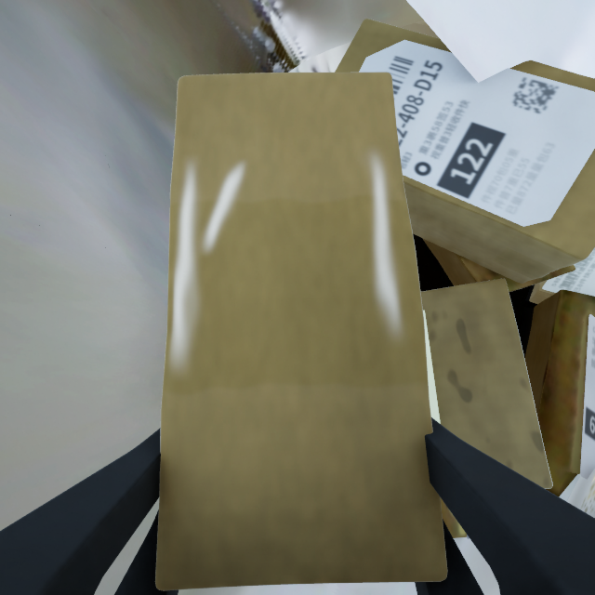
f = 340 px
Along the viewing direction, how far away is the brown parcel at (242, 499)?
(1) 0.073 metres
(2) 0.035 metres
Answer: (1) 0.073 metres
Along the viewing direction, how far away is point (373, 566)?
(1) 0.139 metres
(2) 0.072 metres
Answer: (2) 0.072 metres
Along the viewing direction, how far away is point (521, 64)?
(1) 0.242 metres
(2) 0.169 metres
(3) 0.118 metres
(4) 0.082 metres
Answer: (2) 0.169 metres
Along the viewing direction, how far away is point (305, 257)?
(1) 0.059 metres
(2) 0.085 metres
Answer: (2) 0.085 metres
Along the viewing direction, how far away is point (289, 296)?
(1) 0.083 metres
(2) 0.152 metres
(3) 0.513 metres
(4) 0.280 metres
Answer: (1) 0.083 metres
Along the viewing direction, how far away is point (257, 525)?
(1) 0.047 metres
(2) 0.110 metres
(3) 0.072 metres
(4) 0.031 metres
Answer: (3) 0.072 metres
